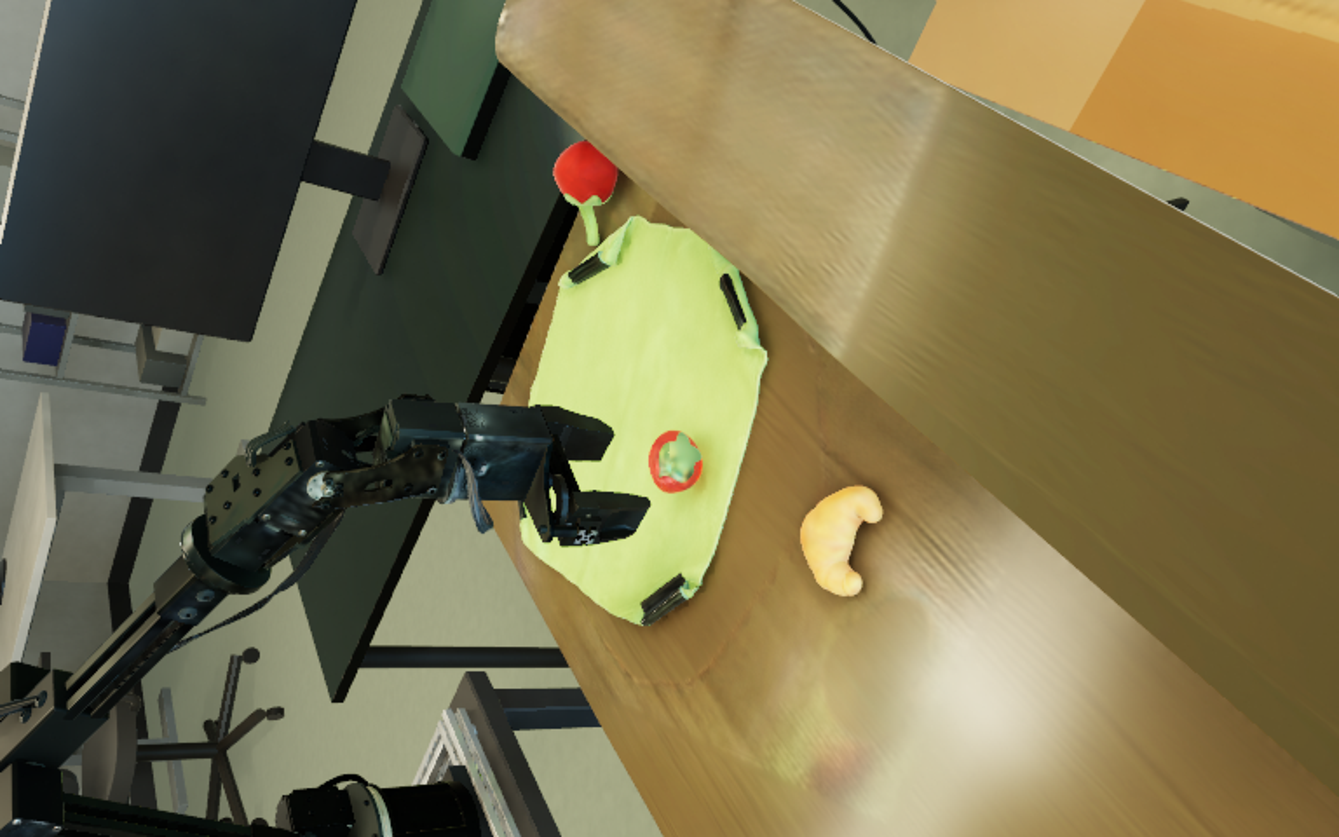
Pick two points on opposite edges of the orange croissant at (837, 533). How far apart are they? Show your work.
Real size: about 6.1 cm
Edges: (822, 587), (851, 486)
Size in pixels = sqrt((851 - 822)^2 + (587 - 486)^2) = 105 px
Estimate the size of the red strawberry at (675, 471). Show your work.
Real size: about 4.3 cm
Edges: (675, 431), (675, 493)
Size in pixels = 493 - 431 = 62 px
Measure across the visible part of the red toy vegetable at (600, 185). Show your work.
Real size: about 4.4 cm
Edges: (570, 202), (617, 177)
Size in pixels = sqrt((617 - 570)^2 + (202 - 177)^2) = 53 px
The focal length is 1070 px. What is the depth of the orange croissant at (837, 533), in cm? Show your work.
Distance = focal length * real size / size in pixels = 1070 * 6.1 / 105 = 62.2 cm
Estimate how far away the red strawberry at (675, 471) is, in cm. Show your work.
Distance = focal length * real size / size in pixels = 1070 * 4.3 / 62 = 74.2 cm
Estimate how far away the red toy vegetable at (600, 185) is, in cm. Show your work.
Distance = focal length * real size / size in pixels = 1070 * 4.4 / 53 = 88.8 cm
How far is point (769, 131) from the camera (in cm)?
54.2
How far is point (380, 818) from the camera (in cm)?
78.8
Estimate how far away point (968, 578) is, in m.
0.564
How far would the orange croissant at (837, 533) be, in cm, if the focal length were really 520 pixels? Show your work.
Distance = focal length * real size / size in pixels = 520 * 6.1 / 105 = 30.2 cm
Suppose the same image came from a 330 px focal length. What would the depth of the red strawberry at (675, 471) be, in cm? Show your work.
Distance = focal length * real size / size in pixels = 330 * 4.3 / 62 = 22.9 cm
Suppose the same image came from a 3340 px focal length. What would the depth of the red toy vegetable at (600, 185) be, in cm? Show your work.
Distance = focal length * real size / size in pixels = 3340 * 4.4 / 53 = 277.3 cm
